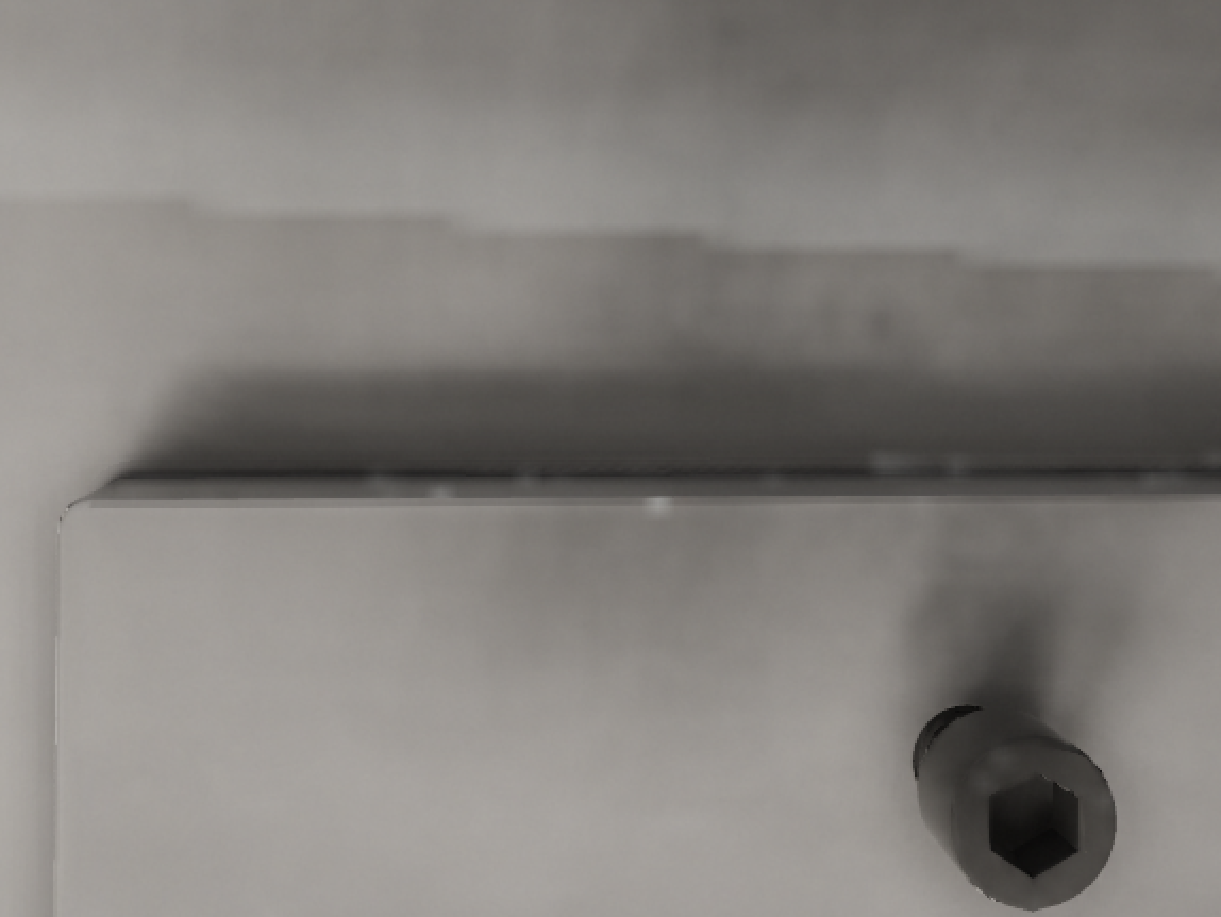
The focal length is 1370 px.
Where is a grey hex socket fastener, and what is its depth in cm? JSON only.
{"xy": [1022, 790], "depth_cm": 10.6}
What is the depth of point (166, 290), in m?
0.126
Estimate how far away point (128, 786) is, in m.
0.112
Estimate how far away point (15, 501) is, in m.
0.125
